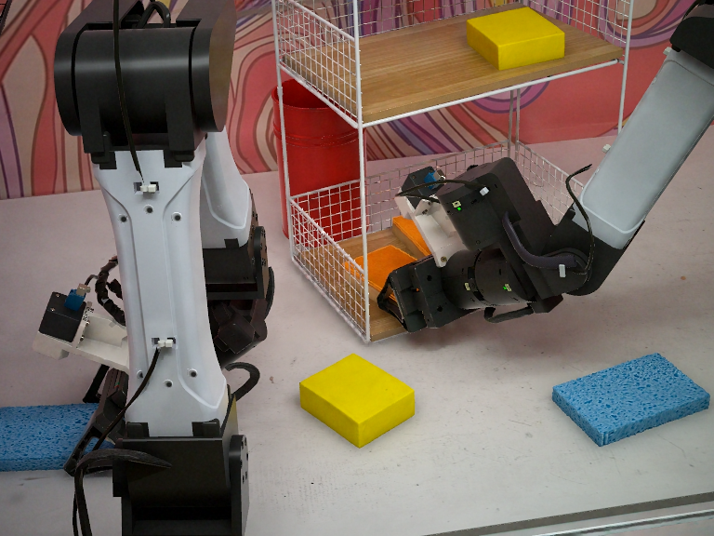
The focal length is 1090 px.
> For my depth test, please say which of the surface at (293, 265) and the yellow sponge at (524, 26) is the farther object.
Farther: the surface at (293, 265)
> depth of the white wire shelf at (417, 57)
That's 1.092 m.
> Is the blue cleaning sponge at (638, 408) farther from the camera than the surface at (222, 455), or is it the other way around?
That's the blue cleaning sponge at (638, 408).
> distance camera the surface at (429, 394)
Estimated at 1.024 m.
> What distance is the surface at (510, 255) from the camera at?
I'd say 0.951 m.
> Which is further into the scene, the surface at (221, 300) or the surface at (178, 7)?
It would be the surface at (178, 7).
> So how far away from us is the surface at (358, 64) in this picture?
Approximately 0.945 m.
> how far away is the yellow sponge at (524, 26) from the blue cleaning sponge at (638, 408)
Estimated: 0.385 m.
